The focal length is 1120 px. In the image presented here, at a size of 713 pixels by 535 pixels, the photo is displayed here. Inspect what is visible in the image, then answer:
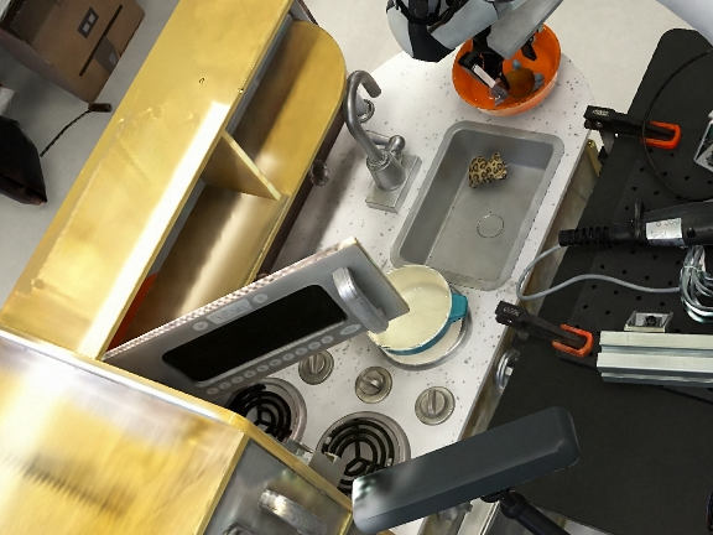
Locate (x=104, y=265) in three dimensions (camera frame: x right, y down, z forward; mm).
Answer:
(-277, -2, 1225)

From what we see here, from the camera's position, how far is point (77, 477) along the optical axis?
1081mm

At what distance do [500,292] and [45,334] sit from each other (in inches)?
24.02

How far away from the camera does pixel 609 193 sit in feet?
4.22

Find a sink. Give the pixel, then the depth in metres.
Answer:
(500, 223), 1.644 metres

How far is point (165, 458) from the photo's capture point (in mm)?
1051

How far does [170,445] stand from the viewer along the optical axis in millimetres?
1057

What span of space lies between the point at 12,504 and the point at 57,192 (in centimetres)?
178.7

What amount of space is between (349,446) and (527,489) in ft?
1.21

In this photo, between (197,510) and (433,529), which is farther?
(433,529)

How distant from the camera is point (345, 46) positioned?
2.63 meters

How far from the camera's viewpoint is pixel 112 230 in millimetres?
1246

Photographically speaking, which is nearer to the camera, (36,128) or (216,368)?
(216,368)

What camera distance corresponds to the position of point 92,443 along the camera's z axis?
109.3 centimetres

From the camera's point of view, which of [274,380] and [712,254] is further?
[274,380]

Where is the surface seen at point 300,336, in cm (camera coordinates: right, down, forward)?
(-6.3, 7.7, 125.2)

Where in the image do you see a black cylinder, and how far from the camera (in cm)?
(678, 223), 117.8 cm

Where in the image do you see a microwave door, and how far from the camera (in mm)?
(232,325), 1201 mm

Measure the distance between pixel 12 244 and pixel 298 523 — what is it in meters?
1.87

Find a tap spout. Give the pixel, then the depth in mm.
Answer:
(360, 135), 1543 mm

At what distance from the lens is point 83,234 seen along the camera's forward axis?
4.134 feet
